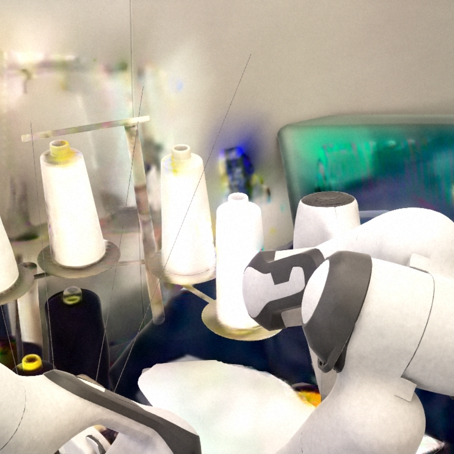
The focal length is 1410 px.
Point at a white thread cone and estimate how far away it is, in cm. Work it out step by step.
Position in the image: (196, 236)
Endpoints: (186, 144), (188, 273)
Size in the image = √((188 − 186)² + (273 − 144)²) = 129 px
Real size ≈ 20.5 cm
Depth = focal length × real size ÷ size in the image = 1410 × 20.5 ÷ 129 = 224.1 cm
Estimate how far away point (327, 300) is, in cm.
134.2
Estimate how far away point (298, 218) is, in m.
1.825
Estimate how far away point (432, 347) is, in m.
1.342
